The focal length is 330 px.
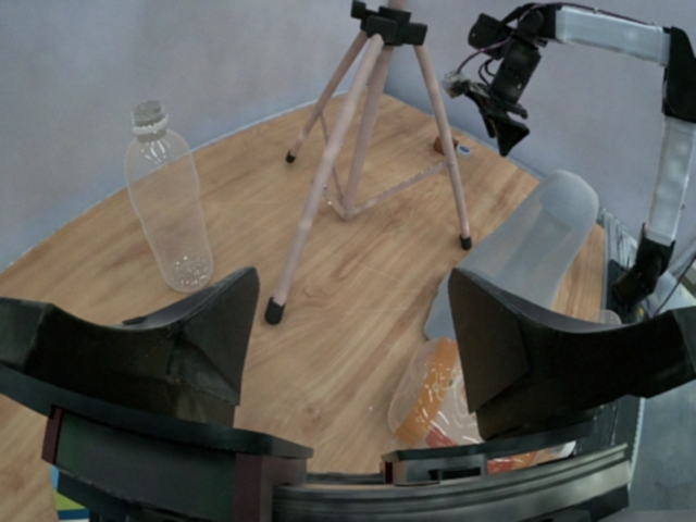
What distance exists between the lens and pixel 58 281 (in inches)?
11.81

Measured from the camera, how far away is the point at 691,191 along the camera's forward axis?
0.471 meters

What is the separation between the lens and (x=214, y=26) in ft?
1.309

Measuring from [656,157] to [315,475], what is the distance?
909 mm

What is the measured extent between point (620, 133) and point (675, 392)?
1.893 feet

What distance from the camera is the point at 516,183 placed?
621mm

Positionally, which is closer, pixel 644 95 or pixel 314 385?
pixel 314 385

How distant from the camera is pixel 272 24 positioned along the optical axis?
48.2cm

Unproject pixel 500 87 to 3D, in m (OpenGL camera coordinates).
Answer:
(0.254, 0.289, -0.451)

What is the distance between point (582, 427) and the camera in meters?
0.067

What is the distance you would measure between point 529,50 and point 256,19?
45.9 centimetres

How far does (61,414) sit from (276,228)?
1.311 ft

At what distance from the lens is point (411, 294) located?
0.389m

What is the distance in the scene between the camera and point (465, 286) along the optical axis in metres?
0.128

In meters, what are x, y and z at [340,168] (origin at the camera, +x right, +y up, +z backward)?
(-0.012, 0.154, -0.528)

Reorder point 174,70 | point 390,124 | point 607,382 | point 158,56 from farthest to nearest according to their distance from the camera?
point 390,124 → point 174,70 → point 158,56 → point 607,382

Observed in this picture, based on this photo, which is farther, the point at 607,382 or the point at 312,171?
the point at 312,171
